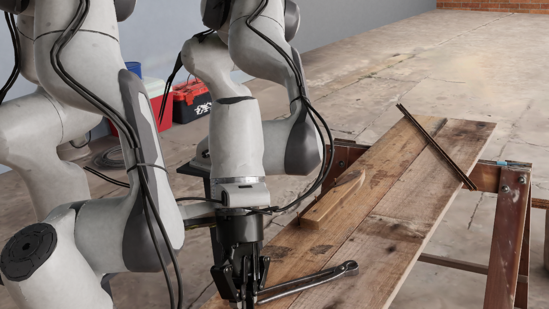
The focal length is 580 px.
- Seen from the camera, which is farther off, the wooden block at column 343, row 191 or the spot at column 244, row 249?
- the wooden block at column 343, row 191
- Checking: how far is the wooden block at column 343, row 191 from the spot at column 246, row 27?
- 53 cm
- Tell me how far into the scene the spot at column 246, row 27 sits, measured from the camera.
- 108 cm
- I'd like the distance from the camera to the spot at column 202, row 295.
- 234 cm
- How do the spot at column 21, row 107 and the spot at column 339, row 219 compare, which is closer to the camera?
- the spot at column 21, row 107
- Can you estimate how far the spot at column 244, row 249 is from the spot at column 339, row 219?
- 49 cm
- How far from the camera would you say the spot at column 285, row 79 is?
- 105 cm
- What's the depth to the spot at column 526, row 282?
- 199 cm
